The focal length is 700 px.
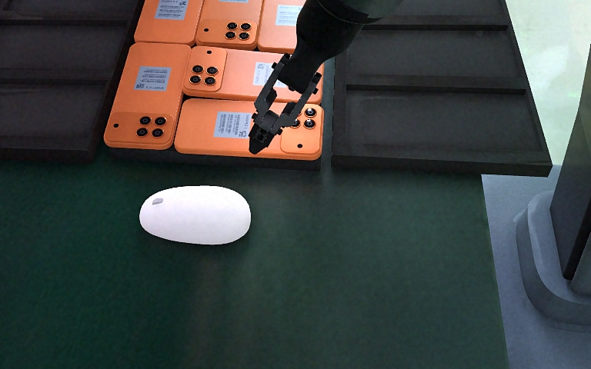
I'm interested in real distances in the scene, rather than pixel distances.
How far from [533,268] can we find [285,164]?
610mm

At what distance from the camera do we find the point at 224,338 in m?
0.653

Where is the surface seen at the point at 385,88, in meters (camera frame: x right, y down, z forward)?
(0.109, -0.116, 0.841)

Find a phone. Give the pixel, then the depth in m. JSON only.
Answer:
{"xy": [136, 113], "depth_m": 0.789}

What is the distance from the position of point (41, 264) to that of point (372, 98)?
41.6 cm

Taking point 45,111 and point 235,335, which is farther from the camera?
point 45,111

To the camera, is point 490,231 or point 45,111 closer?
point 45,111

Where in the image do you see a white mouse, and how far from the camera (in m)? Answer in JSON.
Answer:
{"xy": [222, 221], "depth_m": 0.693}

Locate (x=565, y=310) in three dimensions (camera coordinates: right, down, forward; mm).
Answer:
(448, 209, 1158)

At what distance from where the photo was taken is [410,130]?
0.804 m

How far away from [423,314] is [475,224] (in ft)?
0.412

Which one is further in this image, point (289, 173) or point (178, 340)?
point (289, 173)

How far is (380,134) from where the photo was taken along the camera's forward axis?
2.623 ft

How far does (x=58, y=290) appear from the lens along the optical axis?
683mm

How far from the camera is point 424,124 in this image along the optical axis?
2.658 feet

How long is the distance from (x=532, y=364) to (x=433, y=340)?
579mm

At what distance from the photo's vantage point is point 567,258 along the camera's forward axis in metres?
1.129

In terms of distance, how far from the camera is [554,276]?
1163 mm

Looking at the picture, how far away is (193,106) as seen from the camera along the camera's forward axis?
797mm
